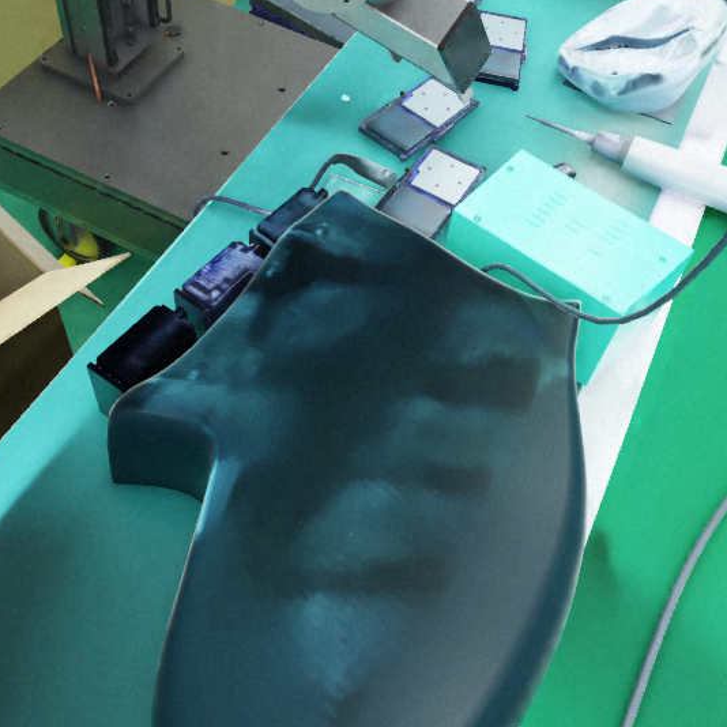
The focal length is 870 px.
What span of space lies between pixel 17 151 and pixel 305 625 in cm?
115.2

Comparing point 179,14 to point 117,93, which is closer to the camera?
point 117,93

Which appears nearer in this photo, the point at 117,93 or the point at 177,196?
the point at 177,196

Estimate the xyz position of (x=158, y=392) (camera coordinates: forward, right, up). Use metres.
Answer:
(0.575, -0.135, -0.019)

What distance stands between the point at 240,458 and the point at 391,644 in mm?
150

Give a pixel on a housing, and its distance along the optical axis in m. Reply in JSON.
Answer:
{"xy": [410, 127], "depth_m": 0.867}

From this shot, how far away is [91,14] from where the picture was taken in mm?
1348

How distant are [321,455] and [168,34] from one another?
4.087ft

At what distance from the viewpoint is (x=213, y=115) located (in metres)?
1.457

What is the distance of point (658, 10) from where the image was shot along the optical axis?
0.936m

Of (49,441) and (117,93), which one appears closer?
(49,441)

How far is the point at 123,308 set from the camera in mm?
727

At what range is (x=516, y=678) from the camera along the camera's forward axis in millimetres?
472

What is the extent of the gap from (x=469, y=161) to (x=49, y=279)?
0.450 meters

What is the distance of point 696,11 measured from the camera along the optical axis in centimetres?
92.2

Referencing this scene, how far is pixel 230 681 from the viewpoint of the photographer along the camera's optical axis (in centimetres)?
46.9

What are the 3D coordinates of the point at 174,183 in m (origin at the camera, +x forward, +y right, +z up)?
(1.360, -0.295, 0.282)

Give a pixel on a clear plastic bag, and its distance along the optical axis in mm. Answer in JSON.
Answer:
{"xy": [658, 22], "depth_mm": 935}

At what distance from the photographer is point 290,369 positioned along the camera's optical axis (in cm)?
59.3
